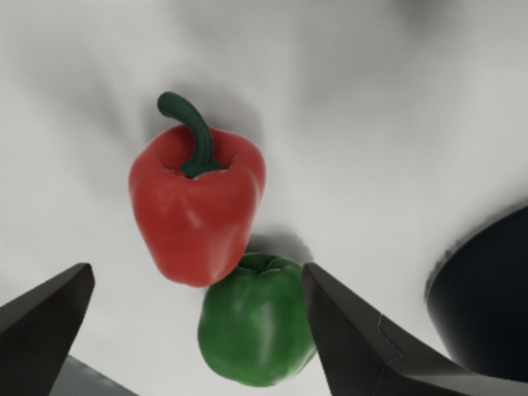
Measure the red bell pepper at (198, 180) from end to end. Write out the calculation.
Actual span ≈ 7.2 cm
Edge pixels: (161, 274), (219, 129)
Span in pixels = sqrt((219 - 161)^2 + (274 - 129)^2) = 156 px
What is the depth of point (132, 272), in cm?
22.1
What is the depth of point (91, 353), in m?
0.291
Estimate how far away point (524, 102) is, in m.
0.149
